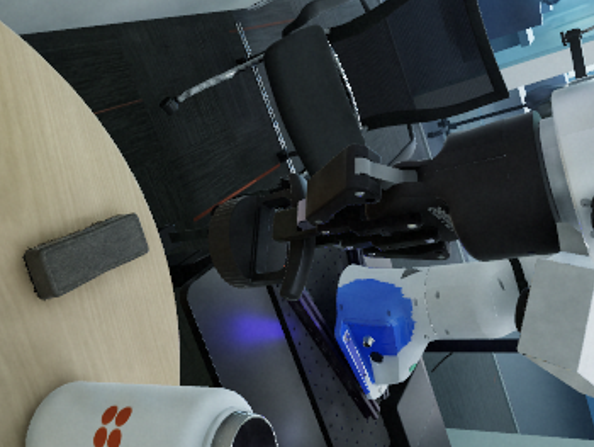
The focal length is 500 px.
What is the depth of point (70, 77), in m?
1.380
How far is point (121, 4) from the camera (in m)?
1.328
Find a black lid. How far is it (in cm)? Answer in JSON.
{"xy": [250, 262], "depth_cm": 35.8}
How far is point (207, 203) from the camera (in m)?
1.728
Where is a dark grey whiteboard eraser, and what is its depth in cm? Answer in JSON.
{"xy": [121, 245], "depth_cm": 54.1}
